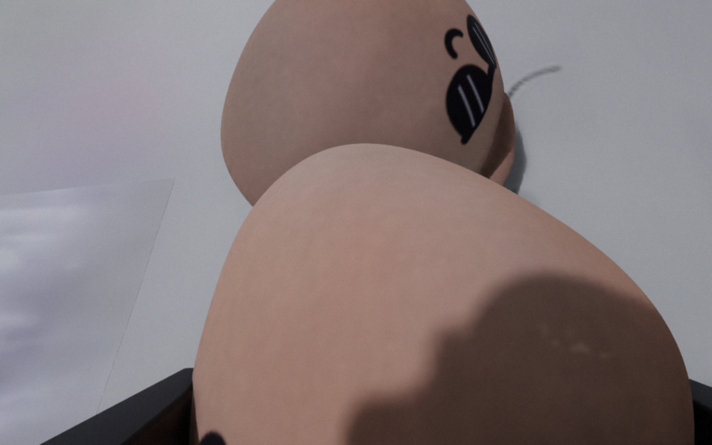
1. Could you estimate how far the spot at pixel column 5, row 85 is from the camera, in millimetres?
It's about 317 millimetres away.
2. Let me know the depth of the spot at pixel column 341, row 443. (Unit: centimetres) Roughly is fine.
Around 7 centimetres.
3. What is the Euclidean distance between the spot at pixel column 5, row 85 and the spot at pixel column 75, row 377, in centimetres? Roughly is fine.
They're about 20 centimetres apart.
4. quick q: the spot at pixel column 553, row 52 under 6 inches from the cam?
No
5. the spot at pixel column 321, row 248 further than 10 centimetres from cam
No
